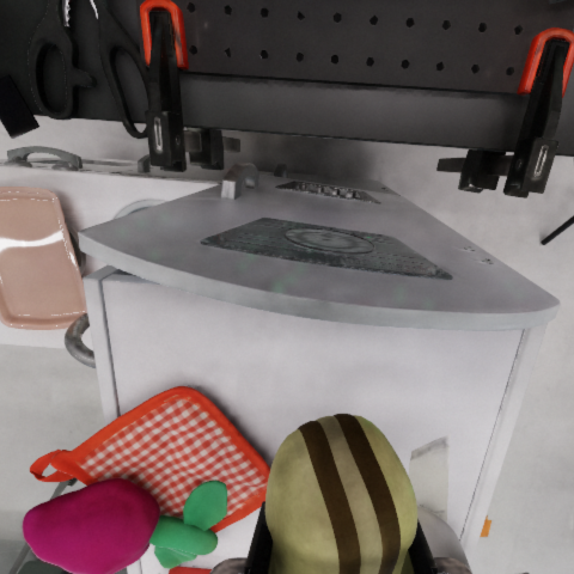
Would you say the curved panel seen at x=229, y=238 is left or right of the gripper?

left

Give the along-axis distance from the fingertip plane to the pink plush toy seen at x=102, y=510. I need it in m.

approx. 0.066 m

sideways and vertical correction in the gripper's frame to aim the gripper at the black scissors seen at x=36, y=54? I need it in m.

left 0.211 m, then up 0.251 m

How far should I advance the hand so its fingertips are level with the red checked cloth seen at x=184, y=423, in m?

approx. 0.079 m

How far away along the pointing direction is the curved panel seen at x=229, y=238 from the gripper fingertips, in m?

approx. 0.067 m

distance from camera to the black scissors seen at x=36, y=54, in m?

approx. 0.270 m

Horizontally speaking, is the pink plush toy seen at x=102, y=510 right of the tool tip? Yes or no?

no

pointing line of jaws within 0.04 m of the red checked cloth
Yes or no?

no

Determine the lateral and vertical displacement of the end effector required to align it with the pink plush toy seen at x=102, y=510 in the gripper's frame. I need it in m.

left 0.135 m, then down 0.042 m

